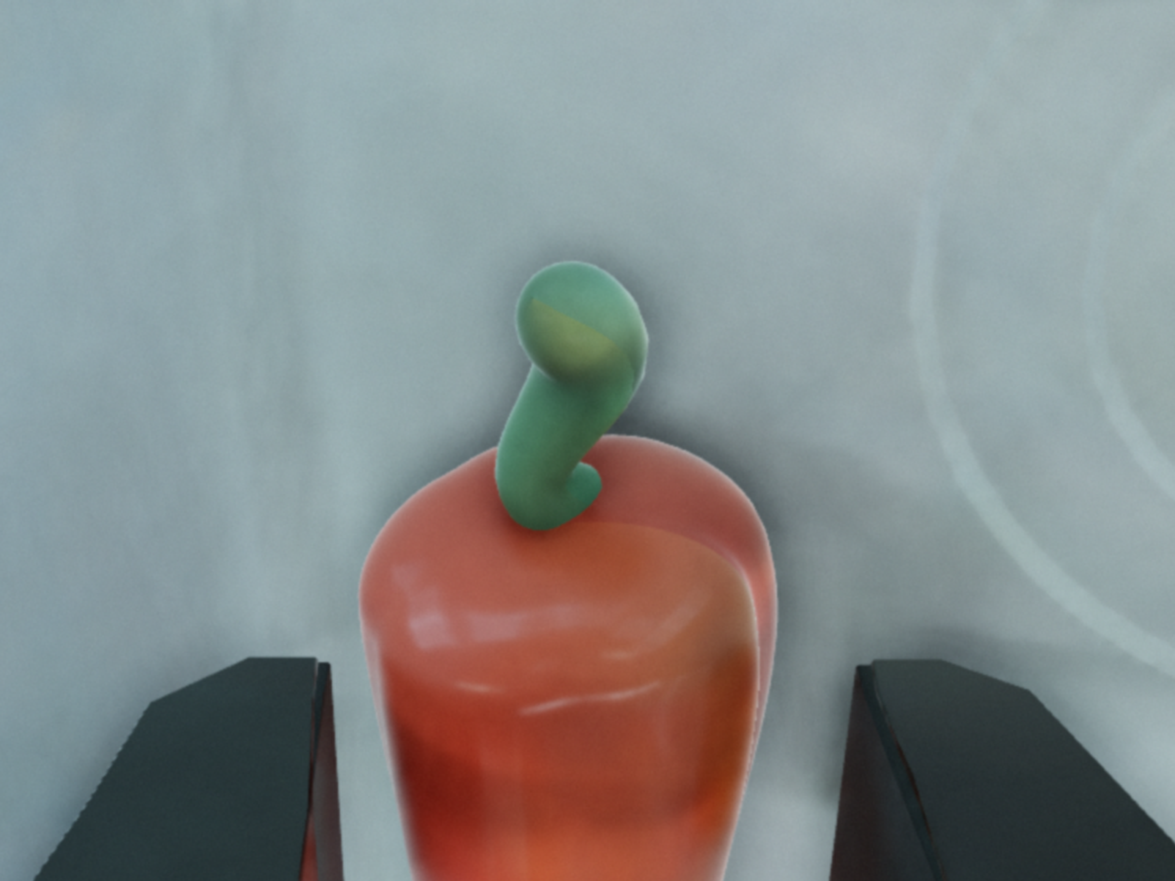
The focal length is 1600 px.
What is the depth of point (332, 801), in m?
0.108
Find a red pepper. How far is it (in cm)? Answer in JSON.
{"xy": [568, 554], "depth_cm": 9.9}
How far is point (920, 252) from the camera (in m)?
0.102
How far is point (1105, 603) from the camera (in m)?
0.110
